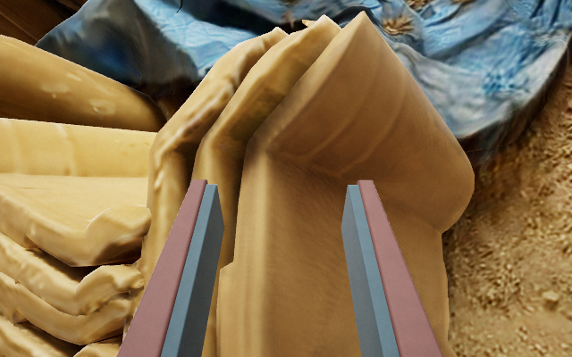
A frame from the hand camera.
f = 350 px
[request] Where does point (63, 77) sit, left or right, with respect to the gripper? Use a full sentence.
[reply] To line up with point (63, 77), the gripper must shift left.
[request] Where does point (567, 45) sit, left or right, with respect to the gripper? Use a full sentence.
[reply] To line up with point (567, 45), the gripper must shift right.
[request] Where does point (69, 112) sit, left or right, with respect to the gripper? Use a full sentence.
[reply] To line up with point (69, 112), the gripper must shift left.
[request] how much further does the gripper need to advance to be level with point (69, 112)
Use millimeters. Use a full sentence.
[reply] Projected onto the approach axis, the distance from the fingertips to point (69, 112) comes to 288 millimeters.
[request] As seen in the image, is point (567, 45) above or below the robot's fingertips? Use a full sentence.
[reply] Point (567, 45) appears above the robot's fingertips in the image.
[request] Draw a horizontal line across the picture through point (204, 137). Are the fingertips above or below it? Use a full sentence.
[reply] The fingertips appear below point (204, 137) in the picture.
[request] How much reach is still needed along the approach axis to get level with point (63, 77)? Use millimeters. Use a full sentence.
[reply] For the fingertips to be even with point (63, 77), the arm must advance 308 millimeters.
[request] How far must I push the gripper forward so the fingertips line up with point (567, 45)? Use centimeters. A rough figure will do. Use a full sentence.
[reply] Counting only the direction the gripper points, point (567, 45) is ahead of the jaw tips by 26 centimeters.
